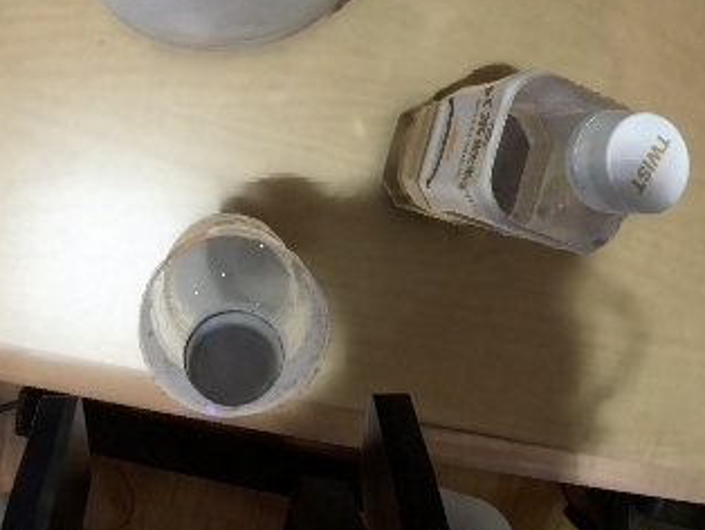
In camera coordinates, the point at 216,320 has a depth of 208 mm.
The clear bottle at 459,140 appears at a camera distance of 297 mm.
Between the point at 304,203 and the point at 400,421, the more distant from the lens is the point at 304,203.
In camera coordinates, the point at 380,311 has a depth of 422 mm.
